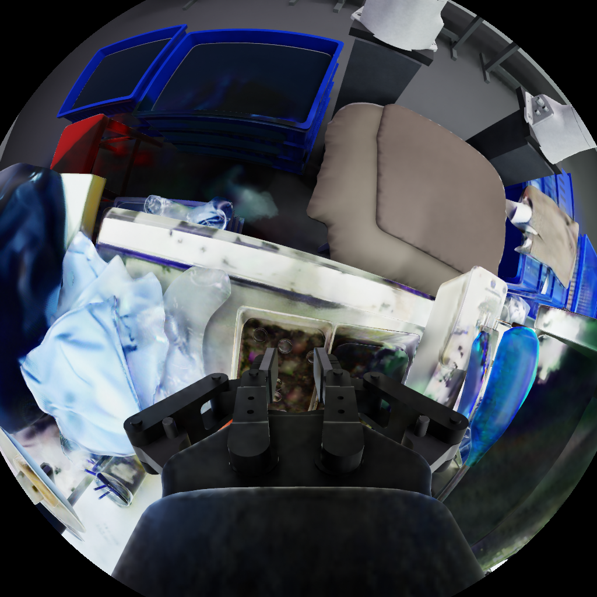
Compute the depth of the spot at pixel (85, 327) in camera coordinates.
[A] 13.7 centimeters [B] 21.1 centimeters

B

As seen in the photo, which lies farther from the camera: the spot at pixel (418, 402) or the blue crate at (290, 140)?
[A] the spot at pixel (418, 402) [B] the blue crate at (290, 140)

B

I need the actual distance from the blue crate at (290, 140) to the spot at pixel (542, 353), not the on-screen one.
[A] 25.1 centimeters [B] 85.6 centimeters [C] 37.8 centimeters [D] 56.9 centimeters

B

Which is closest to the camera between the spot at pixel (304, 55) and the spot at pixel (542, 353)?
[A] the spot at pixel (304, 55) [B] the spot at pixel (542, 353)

B

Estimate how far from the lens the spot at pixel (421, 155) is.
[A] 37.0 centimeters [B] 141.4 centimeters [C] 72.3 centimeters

A

